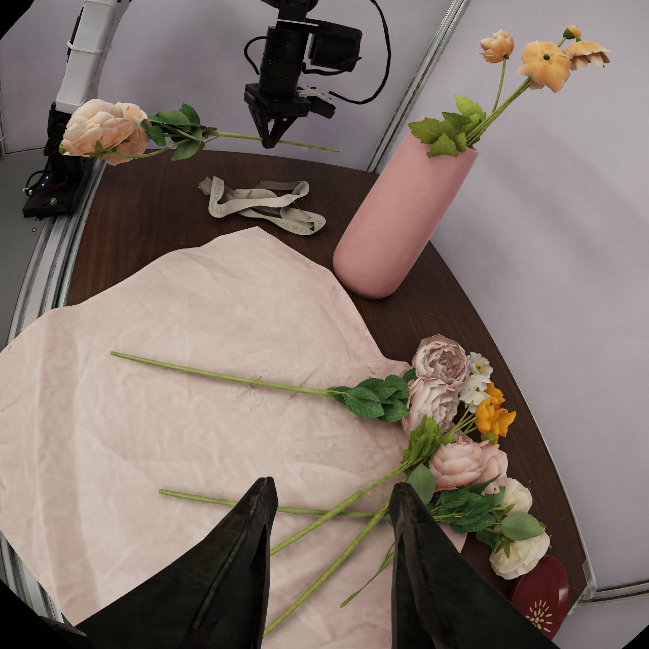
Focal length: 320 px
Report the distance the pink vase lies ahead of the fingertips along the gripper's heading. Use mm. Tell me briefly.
363 mm ahead.
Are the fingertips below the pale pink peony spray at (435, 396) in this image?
Yes.
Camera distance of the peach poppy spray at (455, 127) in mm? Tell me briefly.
Depth: 296 mm.
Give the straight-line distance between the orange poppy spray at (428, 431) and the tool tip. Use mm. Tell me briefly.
My estimate: 282 mm.
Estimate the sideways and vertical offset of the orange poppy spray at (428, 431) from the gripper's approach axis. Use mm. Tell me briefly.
Move 102 mm right and 167 mm down.
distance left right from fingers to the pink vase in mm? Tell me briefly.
From here, 57 mm right.
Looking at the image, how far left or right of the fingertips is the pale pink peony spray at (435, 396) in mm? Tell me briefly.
About 113 mm right, I think.
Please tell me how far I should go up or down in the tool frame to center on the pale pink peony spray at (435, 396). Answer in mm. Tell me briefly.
The gripper should go 141 mm down.
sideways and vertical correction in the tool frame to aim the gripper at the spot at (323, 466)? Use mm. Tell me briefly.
Go 15 mm left and 182 mm down.
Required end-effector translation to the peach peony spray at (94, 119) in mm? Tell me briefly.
Estimate: 256 mm left, 184 mm up and 217 mm forward.
